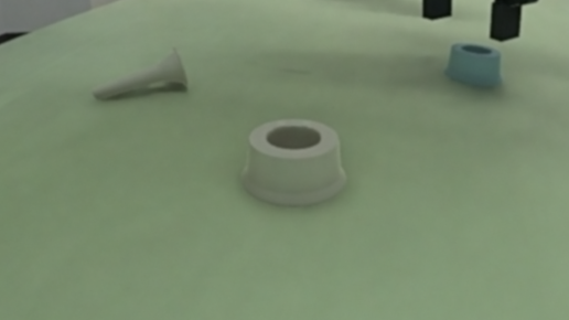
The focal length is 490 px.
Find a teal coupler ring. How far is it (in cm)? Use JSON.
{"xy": [466, 65], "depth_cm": 24.4}
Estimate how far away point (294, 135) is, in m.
0.172
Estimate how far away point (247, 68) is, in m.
0.275
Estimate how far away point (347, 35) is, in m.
0.340
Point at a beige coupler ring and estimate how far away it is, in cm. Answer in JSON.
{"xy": [297, 177], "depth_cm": 14.7}
